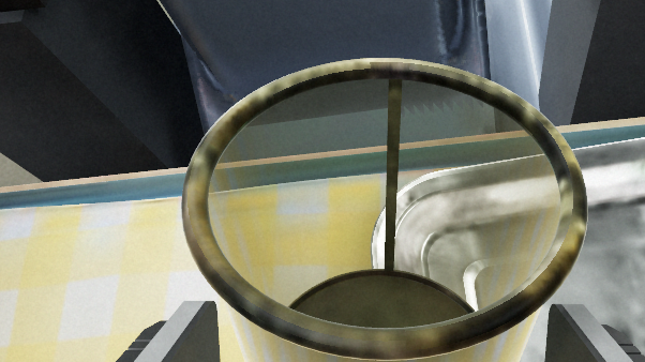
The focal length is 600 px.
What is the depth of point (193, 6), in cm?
40.2
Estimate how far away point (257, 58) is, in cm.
45.3
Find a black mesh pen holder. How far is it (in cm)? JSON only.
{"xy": [431, 262], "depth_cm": 21.8}
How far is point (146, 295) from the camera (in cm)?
29.4
